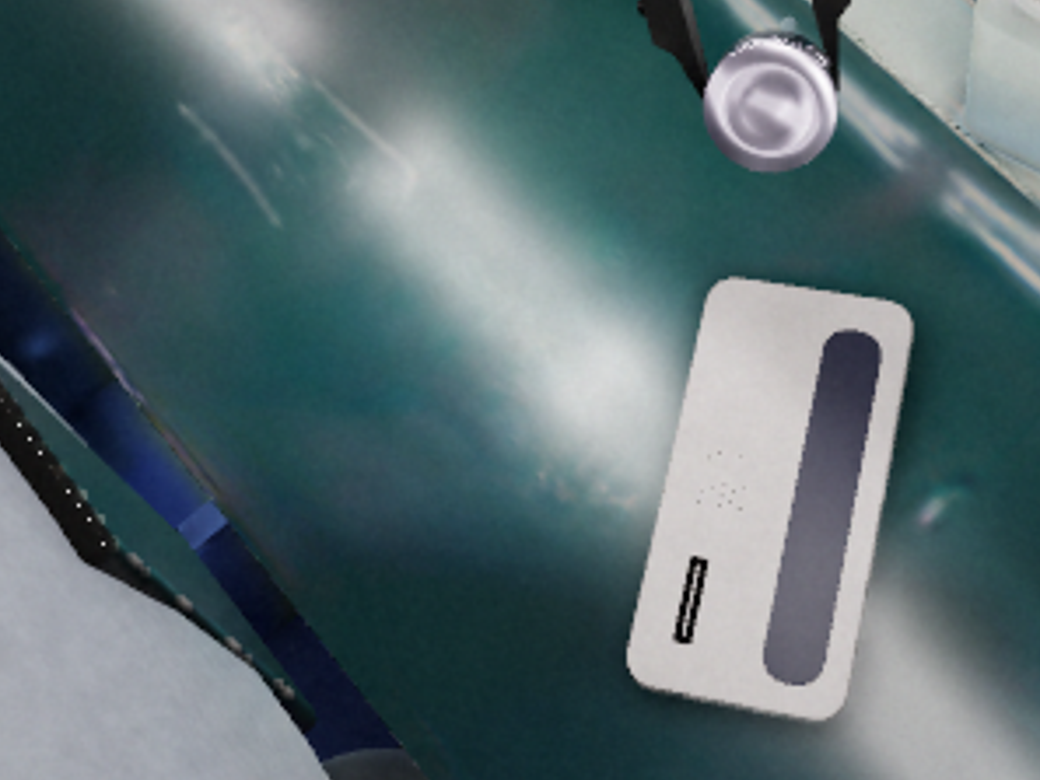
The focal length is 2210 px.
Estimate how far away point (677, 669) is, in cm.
78.5
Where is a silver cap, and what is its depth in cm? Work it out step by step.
Pixel: (775, 103)
Edges: (740, 39), (803, 164)
Span in pixels = √((803 − 740)² + (164 − 39)²) = 140 px
Real span ≈ 4.5 cm
Distance = focal length × real span / span in pixels = 2210 × 4.5 / 140 = 71.0 cm
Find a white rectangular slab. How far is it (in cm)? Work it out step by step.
Pixel: (824, 362)
Edges: (731, 706), (814, 290)
Span in pixels = √((814 − 731)² + (706 − 290)²) = 424 px
Real span ≈ 16.0 cm
Distance = focal length × real span / span in pixels = 2210 × 16.0 / 424 = 83.4 cm
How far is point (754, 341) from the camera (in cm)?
83.9
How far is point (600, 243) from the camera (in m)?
0.88
